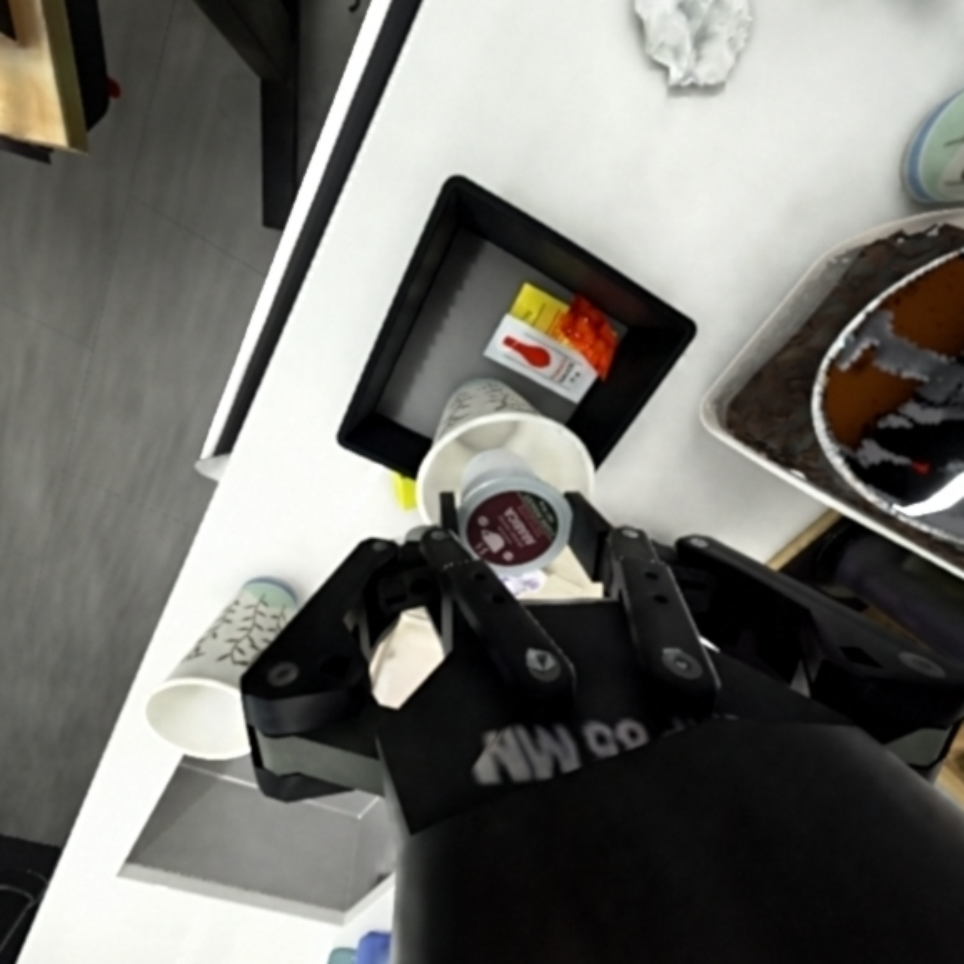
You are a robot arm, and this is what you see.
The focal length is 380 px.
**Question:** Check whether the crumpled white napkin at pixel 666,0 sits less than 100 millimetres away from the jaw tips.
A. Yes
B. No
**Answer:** B

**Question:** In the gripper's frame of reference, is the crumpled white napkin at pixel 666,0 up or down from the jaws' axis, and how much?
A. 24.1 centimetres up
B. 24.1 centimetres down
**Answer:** A

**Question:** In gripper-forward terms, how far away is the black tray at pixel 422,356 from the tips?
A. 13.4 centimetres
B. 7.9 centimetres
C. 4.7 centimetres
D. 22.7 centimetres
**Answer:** A

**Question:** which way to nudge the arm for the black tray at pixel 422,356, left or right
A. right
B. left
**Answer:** B

